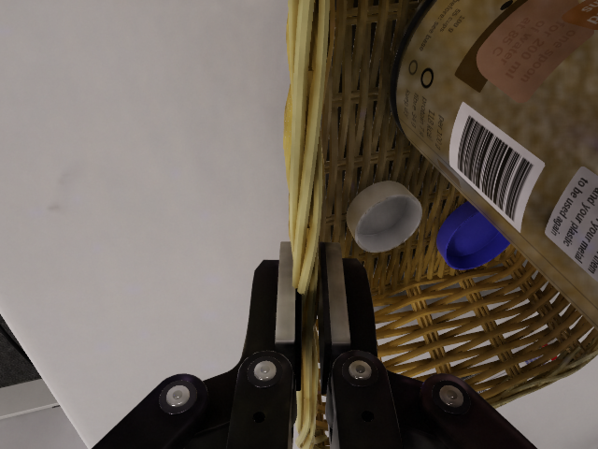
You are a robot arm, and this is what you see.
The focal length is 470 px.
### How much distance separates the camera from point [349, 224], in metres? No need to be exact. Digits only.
0.19

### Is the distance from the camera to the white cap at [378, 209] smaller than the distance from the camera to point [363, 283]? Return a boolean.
False

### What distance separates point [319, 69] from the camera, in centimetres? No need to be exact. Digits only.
8

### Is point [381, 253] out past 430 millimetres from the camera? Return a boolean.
False

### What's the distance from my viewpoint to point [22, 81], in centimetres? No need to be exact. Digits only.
14

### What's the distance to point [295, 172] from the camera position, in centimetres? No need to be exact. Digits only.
10

